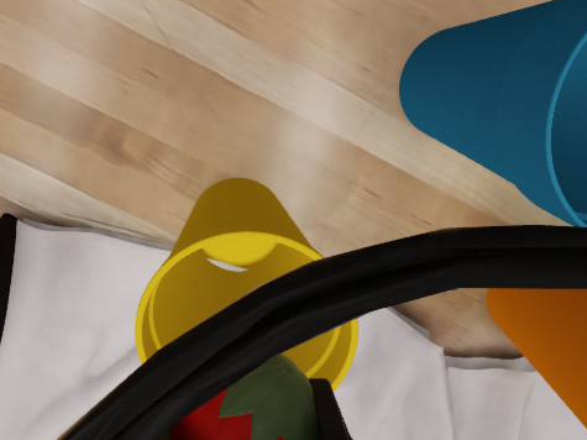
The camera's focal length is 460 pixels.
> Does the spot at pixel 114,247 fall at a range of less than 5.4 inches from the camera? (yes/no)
No
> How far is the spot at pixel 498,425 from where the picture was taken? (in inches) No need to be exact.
14
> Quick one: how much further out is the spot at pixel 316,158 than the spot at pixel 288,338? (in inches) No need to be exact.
9
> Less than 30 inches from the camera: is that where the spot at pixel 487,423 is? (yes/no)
Yes
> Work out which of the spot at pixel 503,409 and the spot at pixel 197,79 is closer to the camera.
spot at pixel 197,79
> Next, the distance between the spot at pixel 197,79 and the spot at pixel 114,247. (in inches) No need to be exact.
5
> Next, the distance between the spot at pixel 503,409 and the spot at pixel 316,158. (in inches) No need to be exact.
8
